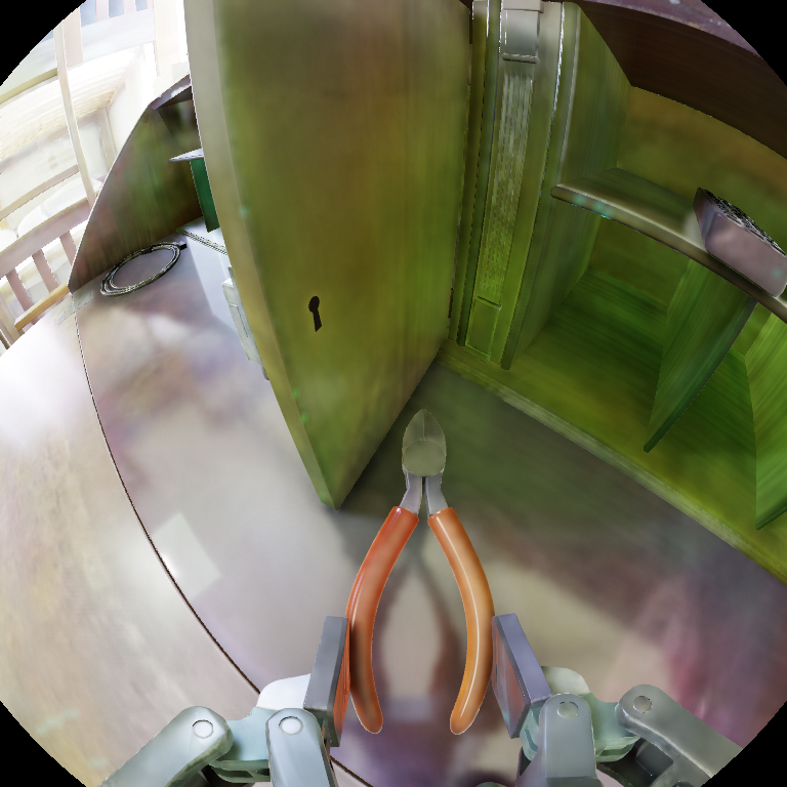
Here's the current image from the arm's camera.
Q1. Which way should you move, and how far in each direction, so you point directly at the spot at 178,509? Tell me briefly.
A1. Just 13.5 centimetres left and 0.3 centimetres up.

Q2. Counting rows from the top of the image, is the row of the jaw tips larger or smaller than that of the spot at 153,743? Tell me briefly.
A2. The row number is smaller for the jaw tips.

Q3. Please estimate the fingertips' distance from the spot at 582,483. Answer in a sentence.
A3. The fingertips are 13.6 centimetres from the spot at 582,483.

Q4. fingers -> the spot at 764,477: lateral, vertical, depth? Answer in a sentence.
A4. Move 27.5 centimetres right, 1.0 centimetres up and 5.3 centimetres forward.

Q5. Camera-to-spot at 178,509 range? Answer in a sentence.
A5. That's 16.7 centimetres.

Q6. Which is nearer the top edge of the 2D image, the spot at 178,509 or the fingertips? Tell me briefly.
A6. The spot at 178,509 is nearer the top of the 2D image than the fingertips.

